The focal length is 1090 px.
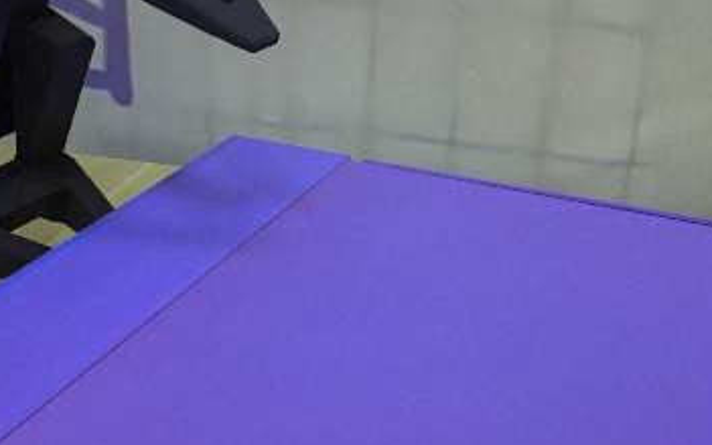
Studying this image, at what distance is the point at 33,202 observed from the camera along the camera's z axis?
1.251ft

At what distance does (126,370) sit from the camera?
0.905 ft

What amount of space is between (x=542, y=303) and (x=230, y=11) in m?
0.121

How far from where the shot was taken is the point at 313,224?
35.7cm

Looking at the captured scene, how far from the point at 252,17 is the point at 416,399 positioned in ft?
0.392

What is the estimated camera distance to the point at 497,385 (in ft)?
0.895

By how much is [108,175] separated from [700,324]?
313mm

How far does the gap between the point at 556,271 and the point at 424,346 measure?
0.205ft

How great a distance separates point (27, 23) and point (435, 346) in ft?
0.613

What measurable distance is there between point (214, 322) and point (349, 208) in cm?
8.6

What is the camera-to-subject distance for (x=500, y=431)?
0.835 ft

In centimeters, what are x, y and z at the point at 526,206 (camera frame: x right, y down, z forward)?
(5.9, -0.6, 37.4)

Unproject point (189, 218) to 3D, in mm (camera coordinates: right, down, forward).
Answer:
(-54, -1, 359)

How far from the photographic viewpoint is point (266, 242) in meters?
0.344

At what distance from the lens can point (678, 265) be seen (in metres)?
0.336

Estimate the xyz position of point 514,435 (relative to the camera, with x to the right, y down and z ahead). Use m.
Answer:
(0.037, 0.050, 0.253)

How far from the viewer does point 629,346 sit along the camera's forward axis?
291 mm

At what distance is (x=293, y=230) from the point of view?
1.157 ft
